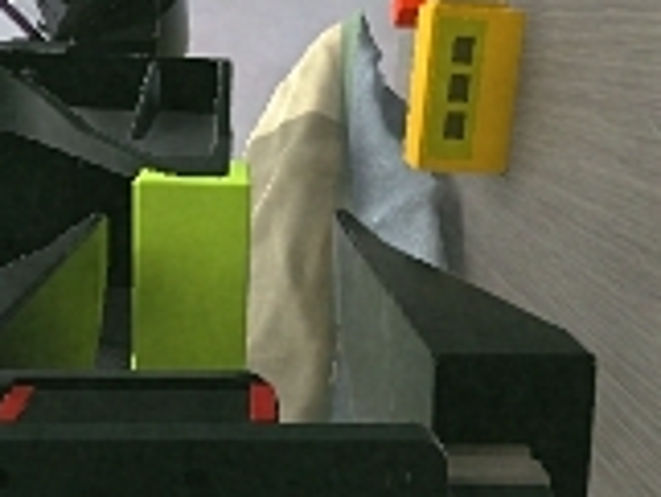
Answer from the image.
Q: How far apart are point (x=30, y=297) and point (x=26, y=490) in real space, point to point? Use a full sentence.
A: Taking depth into account, point (x=30, y=297) and point (x=26, y=490) are 0.044 m apart.
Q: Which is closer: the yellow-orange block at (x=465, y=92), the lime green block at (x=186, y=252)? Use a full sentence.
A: Between the yellow-orange block at (x=465, y=92) and the lime green block at (x=186, y=252), the one that comes first in depth is the lime green block.
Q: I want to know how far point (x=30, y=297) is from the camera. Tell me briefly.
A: The distance between the lens and point (x=30, y=297) is 0.110 m.
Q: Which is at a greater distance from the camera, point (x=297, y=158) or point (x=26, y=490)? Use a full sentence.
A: Between point (x=26, y=490) and point (x=297, y=158), the one that lies farther from the camera is point (x=297, y=158).
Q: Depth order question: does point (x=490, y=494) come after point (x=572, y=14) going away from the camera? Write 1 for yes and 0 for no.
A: 0
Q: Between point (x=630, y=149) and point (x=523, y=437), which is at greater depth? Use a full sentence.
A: Seen from the camera, of point (x=630, y=149) and point (x=523, y=437) the further one is point (x=630, y=149).
